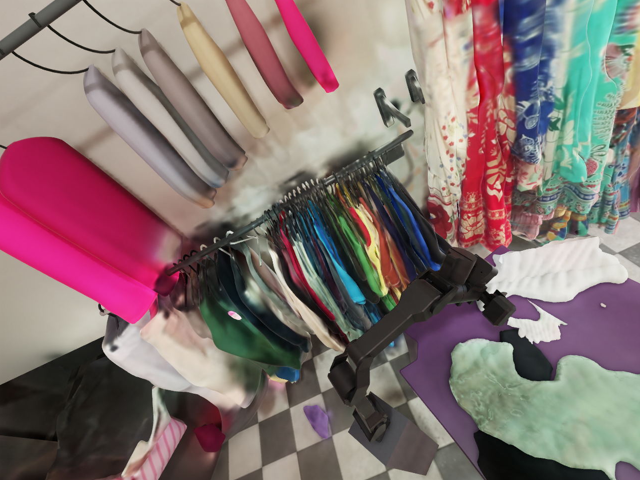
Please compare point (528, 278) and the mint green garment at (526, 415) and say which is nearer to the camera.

The mint green garment at (526, 415).

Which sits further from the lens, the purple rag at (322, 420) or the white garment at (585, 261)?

The purple rag.

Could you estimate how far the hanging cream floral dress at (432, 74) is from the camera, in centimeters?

About 75.5 cm.

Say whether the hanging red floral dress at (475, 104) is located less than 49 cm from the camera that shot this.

No.

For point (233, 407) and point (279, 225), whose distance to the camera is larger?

Point (233, 407).

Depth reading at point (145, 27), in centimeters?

About 77.0 cm.

